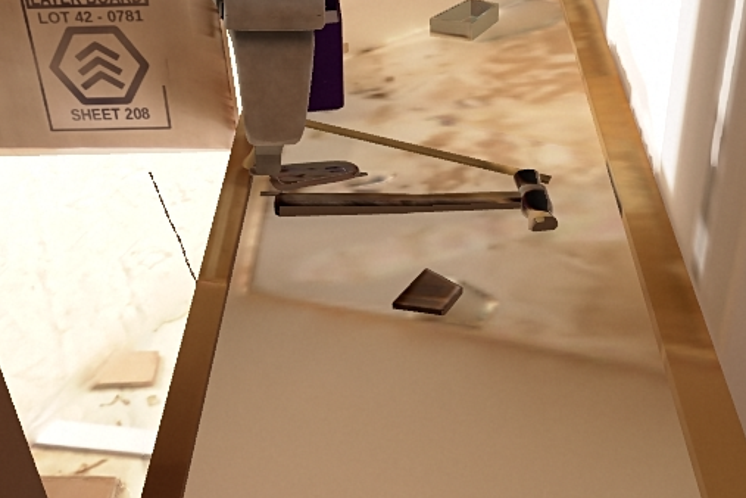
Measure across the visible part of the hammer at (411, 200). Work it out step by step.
True span ≈ 23.8 cm
Endpoints: (273, 200), (551, 200)
Apparent span = 551 − 273 = 278 px
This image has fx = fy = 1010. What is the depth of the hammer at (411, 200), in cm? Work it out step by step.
Distance from the camera = focal length × true span ÷ apparent span = 1010 × 23.8 ÷ 278 = 86.5 cm
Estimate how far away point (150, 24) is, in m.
1.068
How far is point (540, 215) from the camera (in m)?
0.840
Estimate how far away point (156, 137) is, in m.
1.148
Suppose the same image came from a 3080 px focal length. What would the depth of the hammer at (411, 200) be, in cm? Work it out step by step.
Distance from the camera = focal length × true span ÷ apparent span = 3080 × 23.8 ÷ 278 = 263.7 cm
